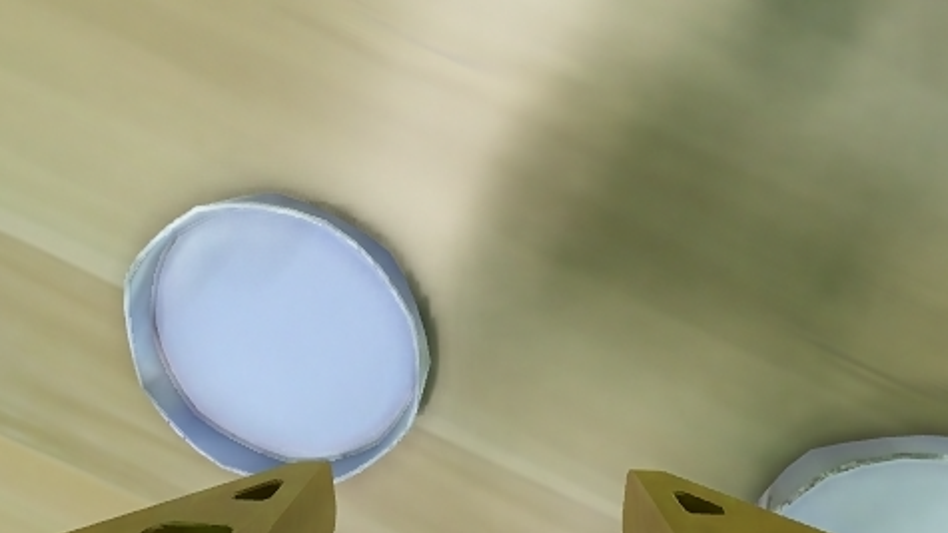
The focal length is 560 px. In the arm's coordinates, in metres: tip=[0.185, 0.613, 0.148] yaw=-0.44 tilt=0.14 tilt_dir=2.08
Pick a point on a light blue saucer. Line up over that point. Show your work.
Light blue saucer: at (316, 332)
Spot straight below the gripper: (521, 263)
Error right in the picture ≈ -0.074 m
Error up in the picture ≈ -0.030 m
Picture right, in the arm's axes = (cos(yaw), sin(yaw)) = (cos(-0.44), sin(-0.44)) = (0.905, -0.426)
Picture up, in the arm's axes = (-sin(yaw), cos(yaw)) = (0.426, 0.905)
Move = error right × picture right + error up × picture up = -0.074 × (0.905, -0.426) + (-0.030) × (0.426, 0.905) = (-0.080, 0.004) m
Goal = tip + move = (0.185, 0.613) + (-0.080, 0.004) = (0.105, 0.617) m
Length of the move = √((-0.080)² + 0.004²) = 0.080 m
Lined up before the move (within 0.02 m)? 0.080 ≥ 0.02, so no
